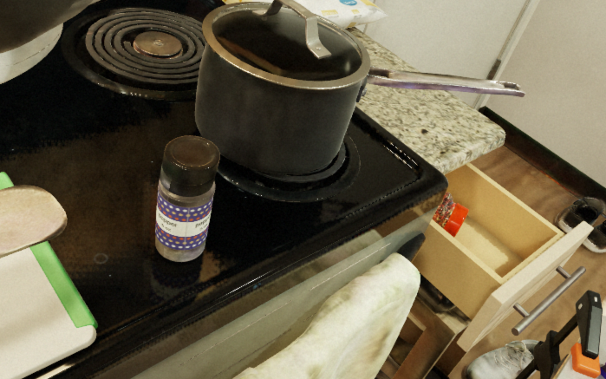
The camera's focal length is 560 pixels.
the counter drawer seen at <505, 261> distance to camera = 856mm.
the spot at pixel <38, 161> camera depth = 542mm.
the small spice bottle seen at <177, 235> distance from the black pot seen at <233, 95> = 151mm.
